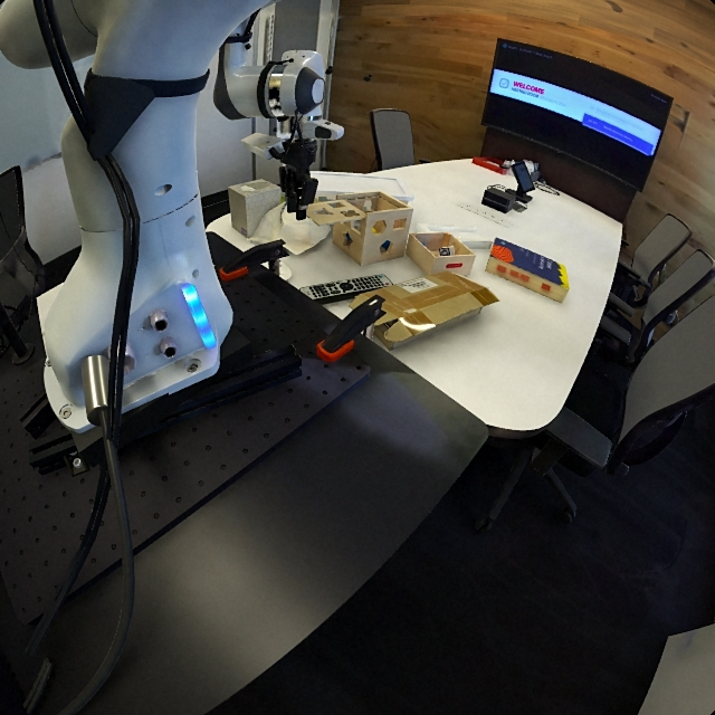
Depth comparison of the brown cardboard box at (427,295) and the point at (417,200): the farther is the point at (417,200).
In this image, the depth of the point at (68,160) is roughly 15.2 cm.
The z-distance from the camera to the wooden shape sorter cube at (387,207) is 85.5 cm.
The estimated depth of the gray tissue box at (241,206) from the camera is 82.4 cm.
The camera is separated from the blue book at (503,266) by 86.0 cm.
